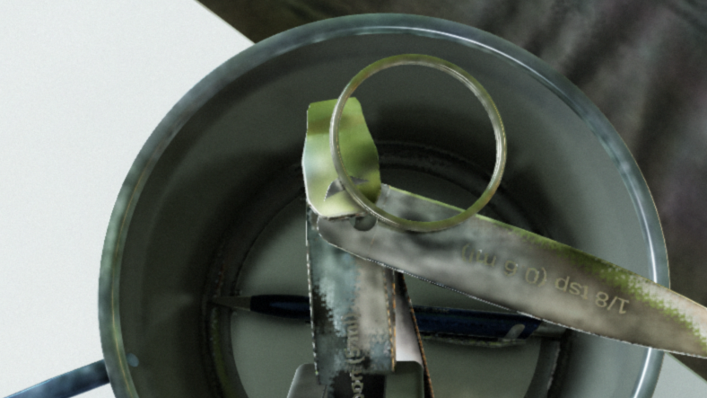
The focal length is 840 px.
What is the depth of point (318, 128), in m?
0.15
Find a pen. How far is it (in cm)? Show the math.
Position in the image: (488, 324)
Edge pixels: (486, 346), (489, 311)
Apparent size = √((489 − 486)² + (346 − 311)²) = 35 px
Physical size ≈ 1.4 cm
Distance from the camera = focal length × physical size / apparent size = 840 × 1.4 / 35 = 33.6 cm
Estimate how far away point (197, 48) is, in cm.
38.4
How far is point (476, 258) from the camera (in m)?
0.14
